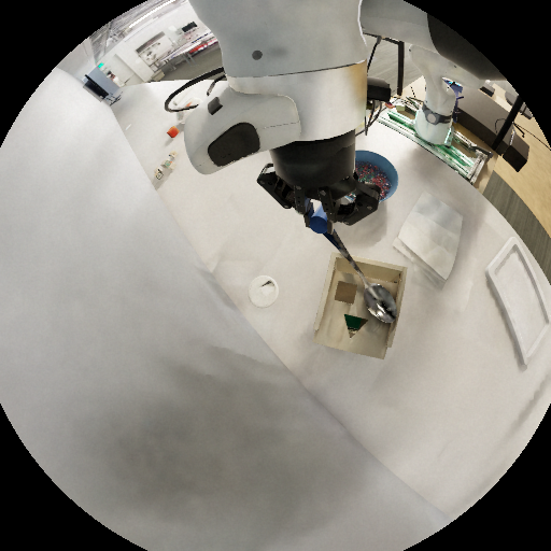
Looking through the camera, the white paper towel at column 432, row 230 is about 423 millimeters away.
The spot at pixel column 165, row 375 appears at a camera distance of 187 millimeters.
Of the spot at pixel column 234, row 68 and the wooden shape sorter cube at column 347, row 294, the one with the larger depth is the wooden shape sorter cube at column 347, row 294.
